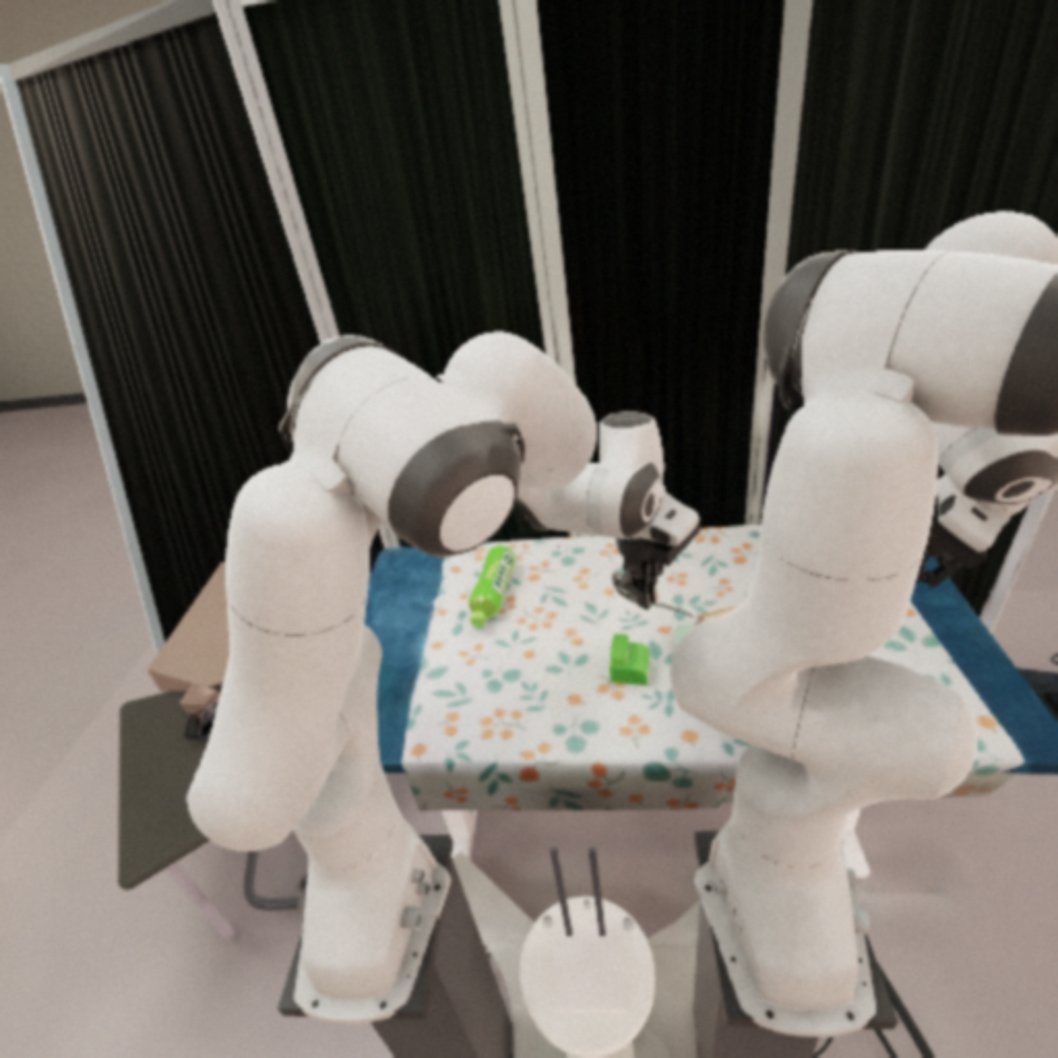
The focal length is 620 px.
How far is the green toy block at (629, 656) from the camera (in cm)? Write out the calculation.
Real span ≈ 7.0 cm
Endpoints: (627, 683), (631, 642)
Span in pixels = √((631 - 627)² + (683 - 642)²) = 41 px
Distance = focal length · real span / span in pixels = 620 · 7.0 / 41 = 105.9 cm
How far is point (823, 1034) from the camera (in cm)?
63.1
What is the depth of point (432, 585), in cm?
135.3
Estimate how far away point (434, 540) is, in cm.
43.0
